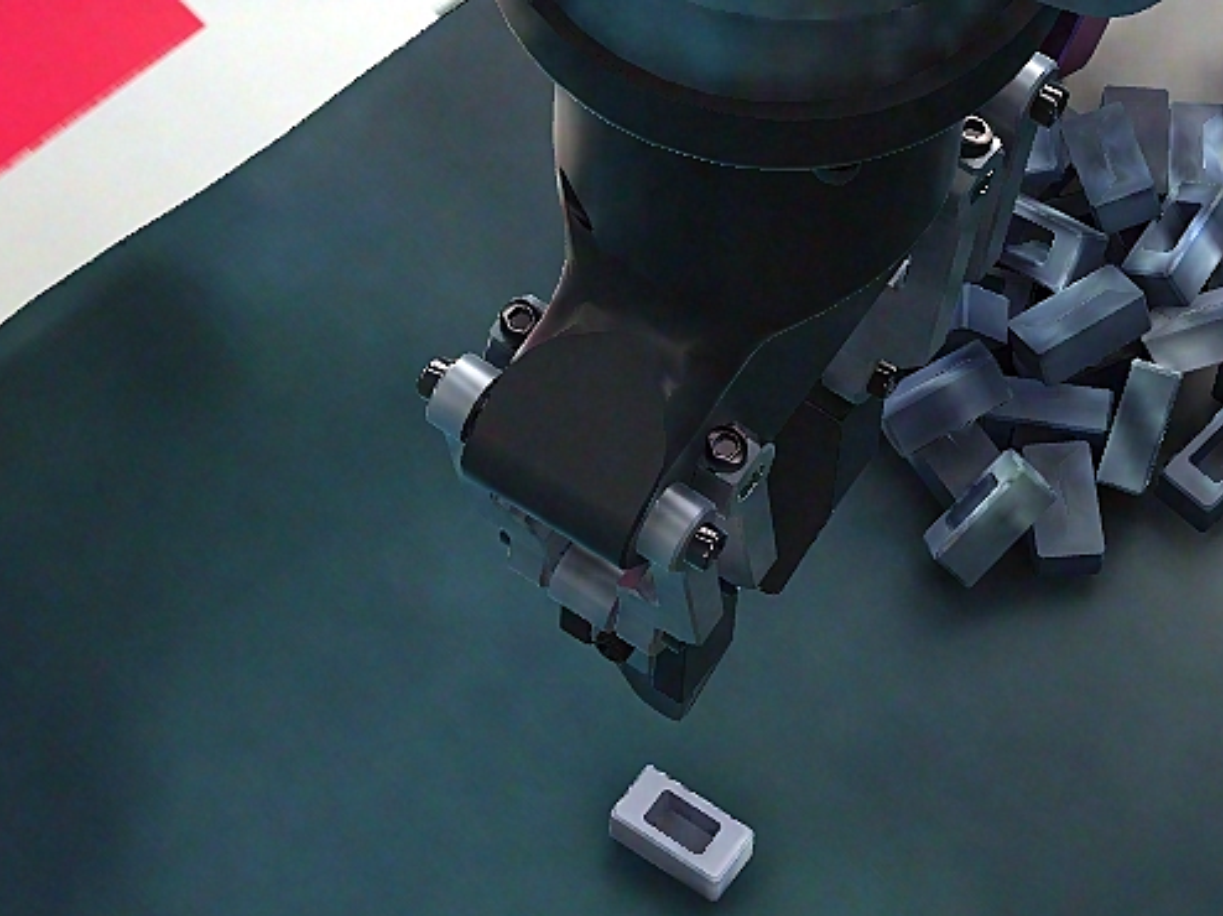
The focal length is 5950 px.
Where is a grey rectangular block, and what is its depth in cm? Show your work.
Pixel: (1006, 481)
Edge pixels: (943, 565), (1034, 470)
Size in the image = sqrt((1034 - 943)**2 + (565 - 470)**2) = 132 px
True size ~ 2.0 cm
Distance = focal length * true size / size in the image = 5950 * 2.0 / 132 = 90.2 cm
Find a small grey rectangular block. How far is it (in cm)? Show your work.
Pixel: (709, 850)
Edge pixels: (623, 795), (739, 871)
Size in the image = sqrt((739 - 623)**2 + (871 - 795)**2) = 139 px
True size ~ 2.1 cm
Distance = focal length * true size / size in the image = 5950 * 2.1 / 139 = 89.9 cm
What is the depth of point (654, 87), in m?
0.650
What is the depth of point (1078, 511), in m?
0.914
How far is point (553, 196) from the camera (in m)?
0.950
